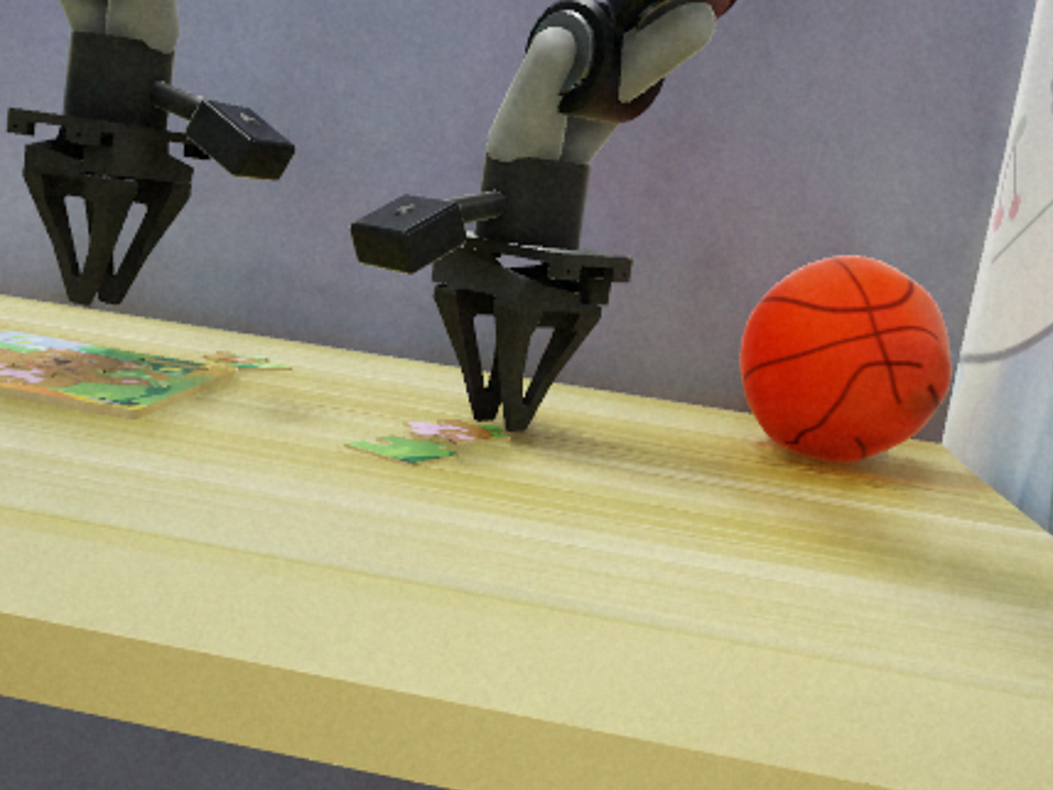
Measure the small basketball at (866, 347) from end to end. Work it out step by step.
True span ~ 11.5 cm
Endpoints: (749, 407), (940, 311)
Span in the image = sqrt((940 - 749)**2 + (407 - 311)**2) = 214 px
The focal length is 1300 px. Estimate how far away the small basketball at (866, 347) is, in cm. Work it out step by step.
Distance = focal length * true span / span in the image = 1300 * 11.5 / 214 = 69.9 cm
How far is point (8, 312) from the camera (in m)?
0.899
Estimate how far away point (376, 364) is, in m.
0.891
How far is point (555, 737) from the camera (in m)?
0.344
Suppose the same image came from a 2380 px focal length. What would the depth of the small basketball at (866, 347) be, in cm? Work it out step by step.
Distance = focal length * true span / span in the image = 2380 * 11.5 / 214 = 127.9 cm
